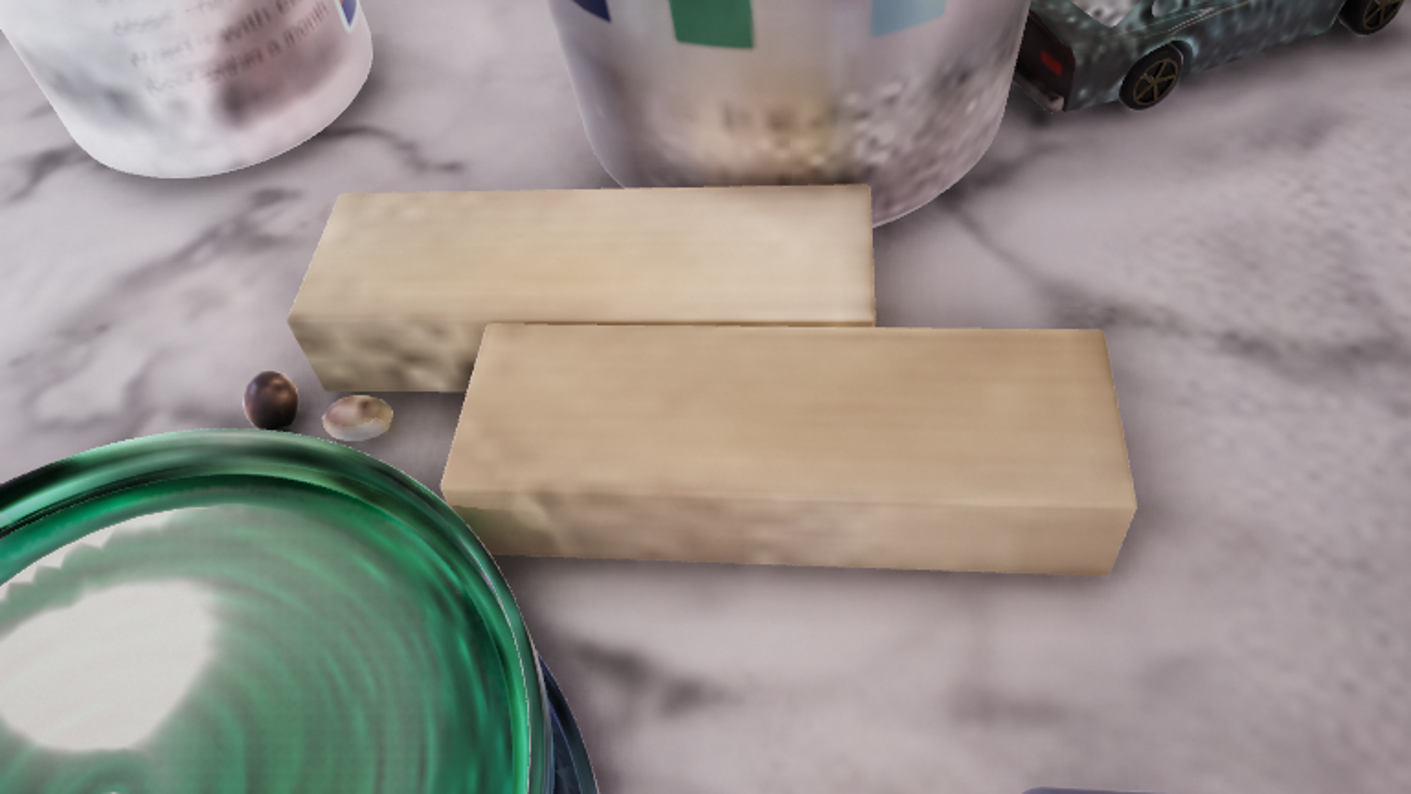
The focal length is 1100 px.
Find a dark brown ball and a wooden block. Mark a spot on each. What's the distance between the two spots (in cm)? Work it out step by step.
Dark brown ball: pixel (272, 394), depth ≈ 14.8 cm
Wooden block: pixel (750, 469), depth ≈ 12.1 cm
Difference across the image ≈ 6.4 cm
Depth difference = 14.8 - 12.1 = 2.7 cm
Straight-line distance = √(difference across the image² + depth difference²) = √(6.4² + 2.7²) = 6.9 cm
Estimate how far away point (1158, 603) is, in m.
0.123
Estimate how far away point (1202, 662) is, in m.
0.119
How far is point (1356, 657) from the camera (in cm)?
11.8
